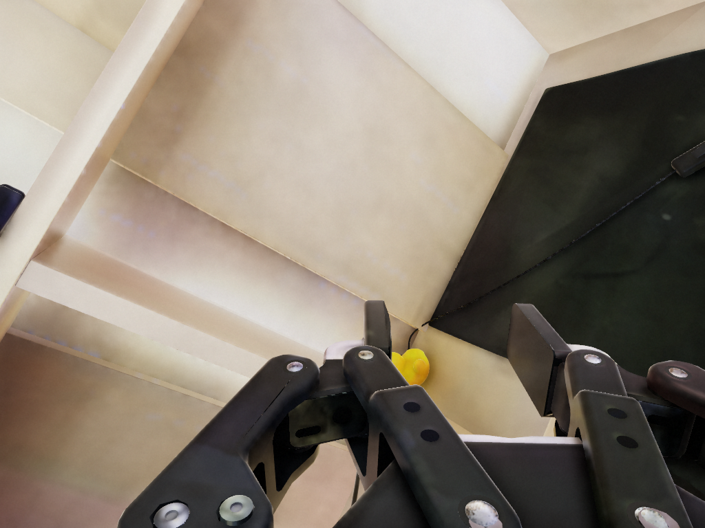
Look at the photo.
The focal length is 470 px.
The photo places the black desk mat at (548, 188) at a depth of 24.2 in.
The point at (146, 504) has a depth from the camera of 3.0 in.
When the cord switch at (691, 159) and the point at (591, 139) are compared by camera distance, the farther is the point at (591, 139).
The real-world distance between the black desk mat at (548, 188) and the cord switch at (691, 159) is approximately 6.6 in.
The depth at the point at (485, 316) is 23.6 in.
From the lens, the point at (106, 96) is about 10.4 in away.
From the viewpoint of this photo, the point at (153, 385) is 20.3 in away.
In the real scene, the point at (119, 211) and the point at (485, 316) are separated by 17.9 in, point to point.
